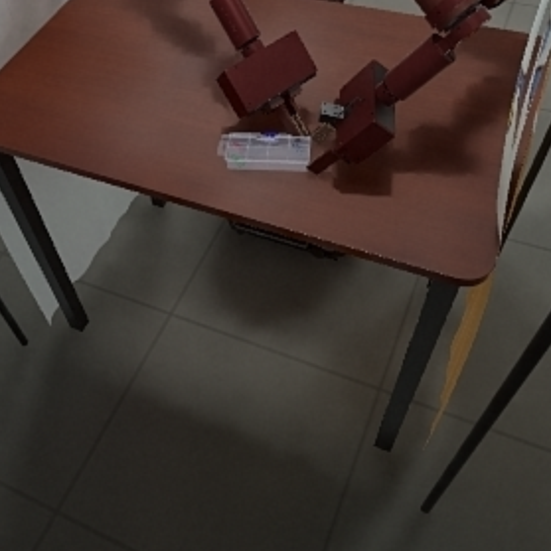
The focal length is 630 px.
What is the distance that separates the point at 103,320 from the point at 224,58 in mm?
856

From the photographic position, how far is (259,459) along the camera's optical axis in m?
1.51

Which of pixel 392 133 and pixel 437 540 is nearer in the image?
pixel 392 133

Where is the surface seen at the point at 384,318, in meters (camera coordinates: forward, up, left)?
(1.749, -0.118, -0.289)

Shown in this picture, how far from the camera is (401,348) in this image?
1696 mm

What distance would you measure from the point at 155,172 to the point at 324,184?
281 millimetres

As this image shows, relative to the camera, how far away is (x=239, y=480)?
4.863 feet

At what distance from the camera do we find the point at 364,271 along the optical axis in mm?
1842

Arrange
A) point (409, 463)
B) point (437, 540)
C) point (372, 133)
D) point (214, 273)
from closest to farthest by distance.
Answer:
point (372, 133)
point (437, 540)
point (409, 463)
point (214, 273)

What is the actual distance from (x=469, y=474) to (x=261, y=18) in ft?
3.65

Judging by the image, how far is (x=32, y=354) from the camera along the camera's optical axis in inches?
65.89

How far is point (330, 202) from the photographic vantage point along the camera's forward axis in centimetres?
99.2

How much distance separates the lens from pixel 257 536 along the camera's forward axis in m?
1.41

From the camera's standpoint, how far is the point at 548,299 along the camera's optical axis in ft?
5.87

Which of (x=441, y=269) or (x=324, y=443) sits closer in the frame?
(x=441, y=269)

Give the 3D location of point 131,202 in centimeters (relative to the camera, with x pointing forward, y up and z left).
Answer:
(200.5, 23.9, 47.3)

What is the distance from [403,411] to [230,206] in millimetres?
626
